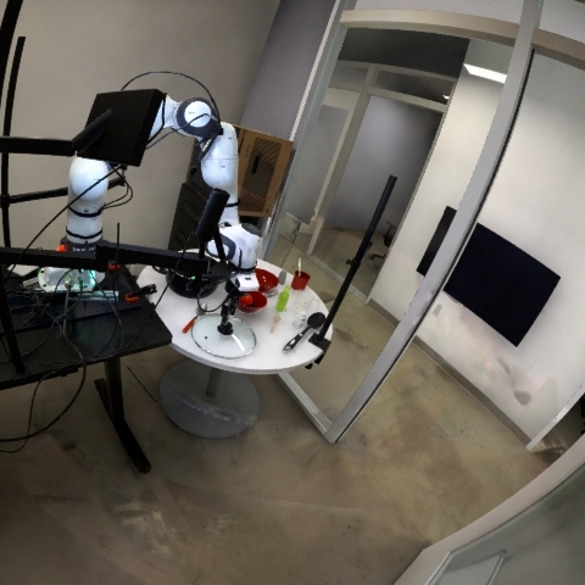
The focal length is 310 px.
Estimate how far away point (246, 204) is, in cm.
173.6
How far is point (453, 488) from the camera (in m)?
1.54
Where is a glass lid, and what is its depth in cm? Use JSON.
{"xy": [218, 335], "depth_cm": 109.3}
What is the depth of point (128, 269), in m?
1.08
